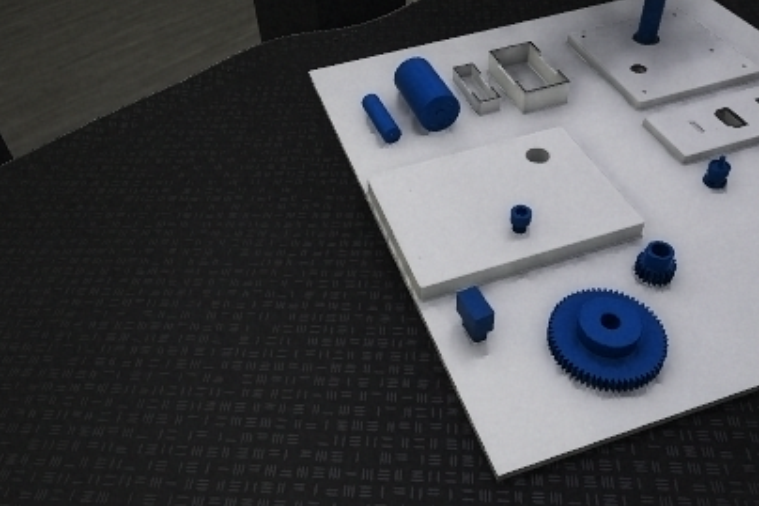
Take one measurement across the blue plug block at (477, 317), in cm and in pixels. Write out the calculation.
Actual size ≈ 3.0 cm
Edge pixels: (466, 289), (486, 337)
Size in the image = √((486 - 466)² + (337 - 289)²) = 52 px
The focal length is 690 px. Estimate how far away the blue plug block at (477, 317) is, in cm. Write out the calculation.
Distance = focal length · actual size / size in the image = 690 · 3.0 / 52 = 39.8 cm
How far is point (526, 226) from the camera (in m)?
0.43
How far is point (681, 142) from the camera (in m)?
0.49
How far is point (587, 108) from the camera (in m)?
0.54
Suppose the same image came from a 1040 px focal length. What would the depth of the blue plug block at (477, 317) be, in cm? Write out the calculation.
Distance = focal length · actual size / size in the image = 1040 · 3.0 / 52 = 60.0 cm
